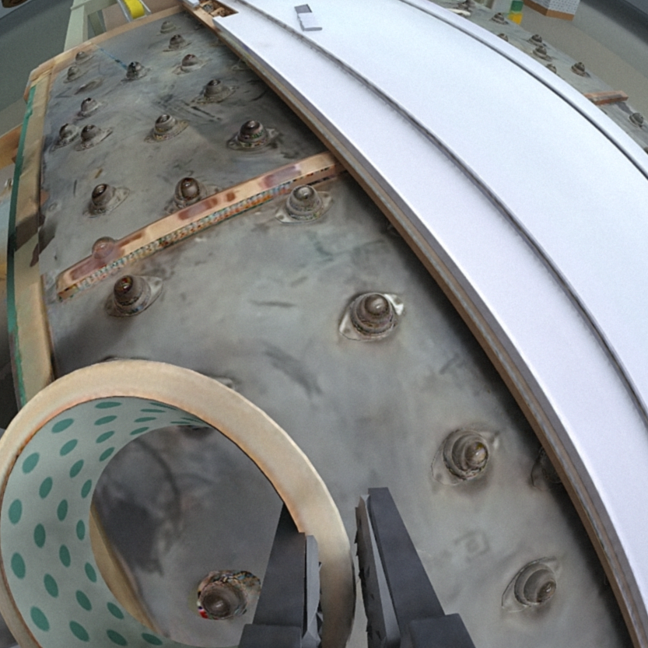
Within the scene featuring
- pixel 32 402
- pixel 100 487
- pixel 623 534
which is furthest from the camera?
pixel 100 487

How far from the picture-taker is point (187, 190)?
245 millimetres

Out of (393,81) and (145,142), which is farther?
(145,142)

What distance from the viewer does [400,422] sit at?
0.198m

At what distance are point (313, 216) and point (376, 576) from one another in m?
0.233

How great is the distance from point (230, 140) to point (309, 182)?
0.307ft

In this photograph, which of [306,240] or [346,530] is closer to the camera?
[346,530]

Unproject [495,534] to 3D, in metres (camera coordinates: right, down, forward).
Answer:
(0.098, 0.120, 0.170)

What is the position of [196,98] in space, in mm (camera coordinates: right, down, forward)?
(-136, -242, 323)

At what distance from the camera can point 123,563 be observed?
0.157 metres

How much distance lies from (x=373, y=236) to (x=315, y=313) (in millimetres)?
72

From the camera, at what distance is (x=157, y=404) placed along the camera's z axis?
0.242 feet

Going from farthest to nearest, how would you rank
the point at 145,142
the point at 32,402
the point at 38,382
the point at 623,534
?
1. the point at 145,142
2. the point at 38,382
3. the point at 623,534
4. the point at 32,402

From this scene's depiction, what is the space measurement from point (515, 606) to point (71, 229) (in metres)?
0.421

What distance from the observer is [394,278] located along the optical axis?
0.770ft

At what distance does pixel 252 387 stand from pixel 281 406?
2.0cm

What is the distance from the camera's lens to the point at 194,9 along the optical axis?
1.324 ft

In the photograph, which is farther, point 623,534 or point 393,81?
point 393,81

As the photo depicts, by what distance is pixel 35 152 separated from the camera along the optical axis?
1.005 feet

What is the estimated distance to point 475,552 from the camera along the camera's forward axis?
166 millimetres

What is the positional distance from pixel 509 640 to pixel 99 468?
0.237 meters

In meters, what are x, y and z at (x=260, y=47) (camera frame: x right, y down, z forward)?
(-0.062, -0.279, 0.292)

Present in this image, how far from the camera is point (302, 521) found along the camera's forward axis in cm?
6.2
